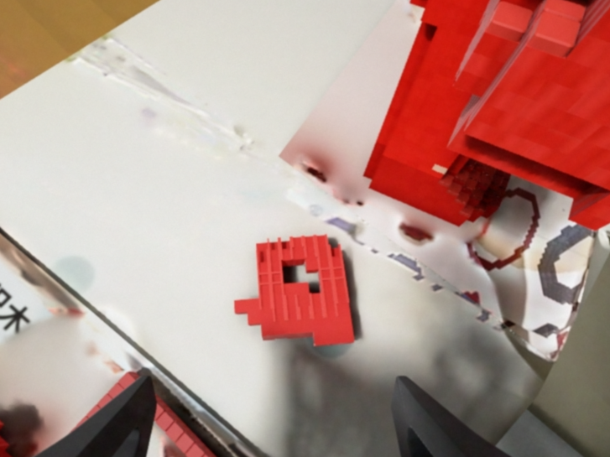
The distance separating the surface at 16,314 from the fingertips is 7.1 in.
The approach depth from the fingertips to the surface at 211,112 is about 8.1 in.
The remaining forward travel before the fingers are even with the surface at 313,240 is 4.3 in.
The tool-frame vertical offset from the gripper line to the surface at 313,240 comes out to 0.1 in up.
